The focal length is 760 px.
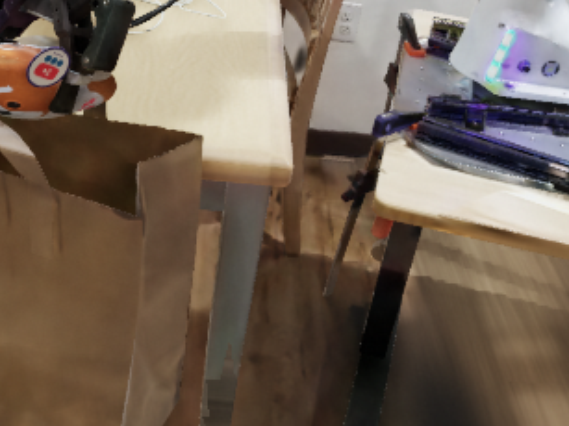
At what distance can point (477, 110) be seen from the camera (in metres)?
1.031

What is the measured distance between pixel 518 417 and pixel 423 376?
0.207 m

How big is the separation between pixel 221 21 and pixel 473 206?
1.623 feet

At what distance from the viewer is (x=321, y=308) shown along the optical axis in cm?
180.0

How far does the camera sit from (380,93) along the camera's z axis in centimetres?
227.9

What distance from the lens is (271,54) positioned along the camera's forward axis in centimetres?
107.2

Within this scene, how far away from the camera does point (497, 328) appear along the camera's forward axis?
5.991ft

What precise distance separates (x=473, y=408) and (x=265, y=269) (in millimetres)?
585

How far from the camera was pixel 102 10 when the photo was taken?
1.880 feet

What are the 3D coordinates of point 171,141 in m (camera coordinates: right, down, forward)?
(-0.112, -0.071, 0.754)

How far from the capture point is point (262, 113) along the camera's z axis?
924 millimetres

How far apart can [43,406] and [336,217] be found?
140.8 cm

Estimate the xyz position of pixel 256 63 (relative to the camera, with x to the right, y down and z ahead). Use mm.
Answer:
(-38, -205, 1040)

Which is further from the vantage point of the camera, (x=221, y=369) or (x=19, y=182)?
(x=221, y=369)

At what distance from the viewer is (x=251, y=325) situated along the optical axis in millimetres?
1723

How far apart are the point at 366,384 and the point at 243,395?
0.250 metres

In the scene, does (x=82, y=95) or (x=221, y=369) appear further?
(x=221, y=369)

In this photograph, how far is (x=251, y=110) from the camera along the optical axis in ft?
3.044

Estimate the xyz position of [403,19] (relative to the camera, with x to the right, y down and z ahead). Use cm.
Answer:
(19.8, -32.4, 126.6)

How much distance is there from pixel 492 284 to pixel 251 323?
2.141ft

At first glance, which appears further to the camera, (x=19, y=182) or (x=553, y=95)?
(x=553, y=95)
